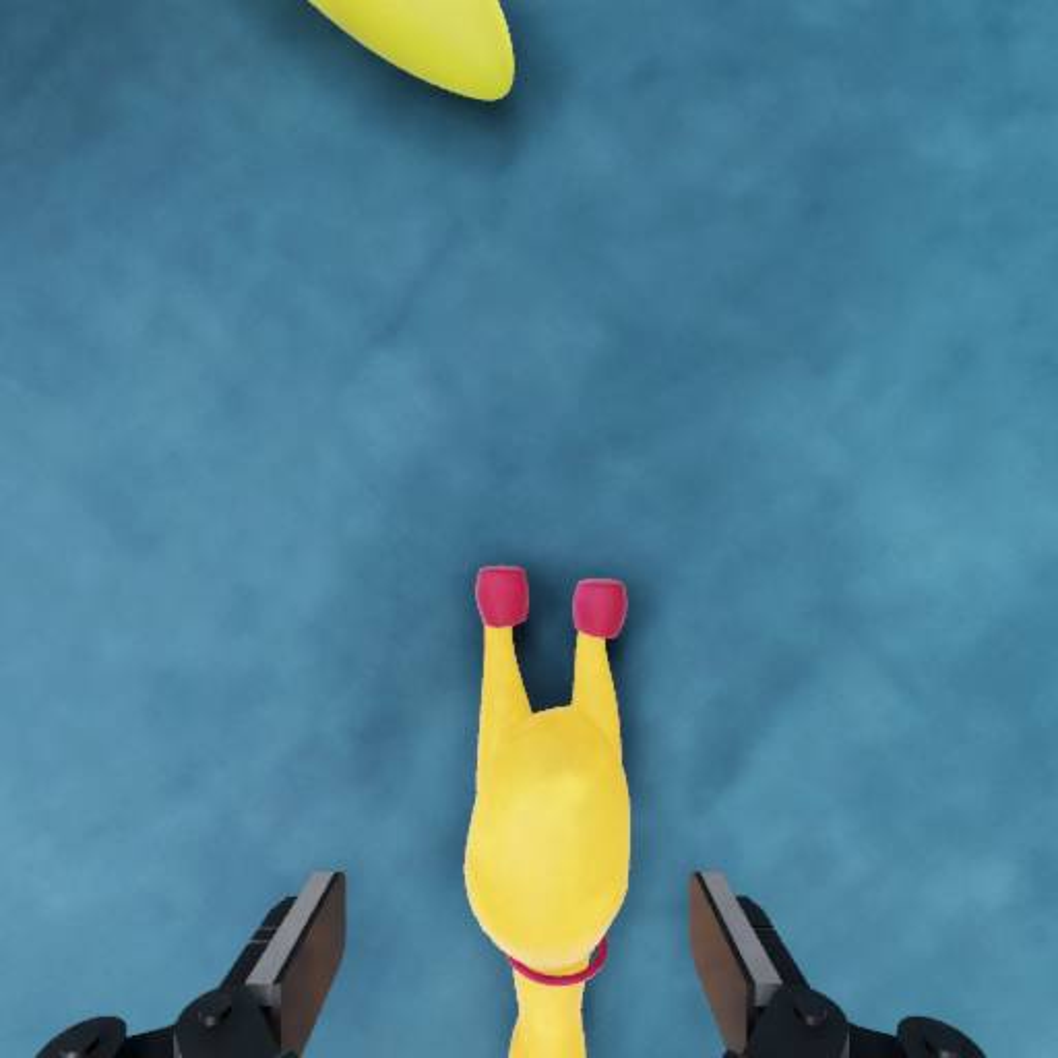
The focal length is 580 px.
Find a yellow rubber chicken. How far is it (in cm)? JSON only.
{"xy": [577, 813], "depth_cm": 13.7}
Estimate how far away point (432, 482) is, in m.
0.170
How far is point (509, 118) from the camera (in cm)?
17.0
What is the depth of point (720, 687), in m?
0.169
